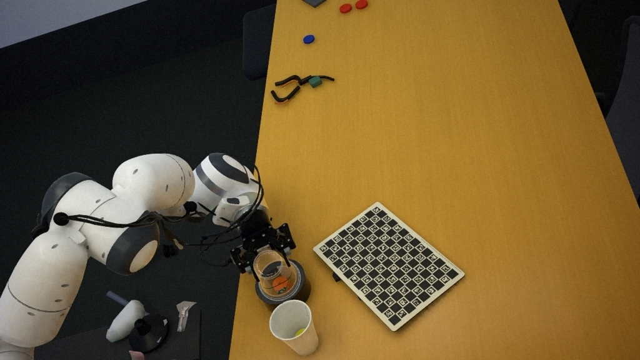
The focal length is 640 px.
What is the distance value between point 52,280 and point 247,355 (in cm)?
49.4

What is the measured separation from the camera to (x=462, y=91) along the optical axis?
1.708 m

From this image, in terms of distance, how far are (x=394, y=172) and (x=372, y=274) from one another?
1.005ft

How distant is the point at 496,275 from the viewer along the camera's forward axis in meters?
1.325

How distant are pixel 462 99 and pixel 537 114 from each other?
20.0 cm

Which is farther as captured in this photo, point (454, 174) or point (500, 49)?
point (500, 49)

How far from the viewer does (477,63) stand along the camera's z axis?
1.762 metres

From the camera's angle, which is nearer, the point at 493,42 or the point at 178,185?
the point at 178,185

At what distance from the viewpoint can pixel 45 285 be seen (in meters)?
1.027

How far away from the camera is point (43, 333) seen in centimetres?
106.9

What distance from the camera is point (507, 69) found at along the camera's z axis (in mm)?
1713

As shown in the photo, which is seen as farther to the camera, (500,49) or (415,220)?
(500,49)

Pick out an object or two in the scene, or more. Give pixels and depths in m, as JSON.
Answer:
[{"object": "white cup", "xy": [290, 310], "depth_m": 1.320}, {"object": "clear plastic cup", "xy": [275, 281], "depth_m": 1.319}]

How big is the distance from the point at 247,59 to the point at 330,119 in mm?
933

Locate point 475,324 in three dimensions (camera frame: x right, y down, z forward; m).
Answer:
(0.310, 0.288, 1.268)

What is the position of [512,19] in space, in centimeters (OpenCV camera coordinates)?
(55.8, -46.6, 184.1)

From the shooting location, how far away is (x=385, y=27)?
1993 millimetres

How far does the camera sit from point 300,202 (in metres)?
1.619
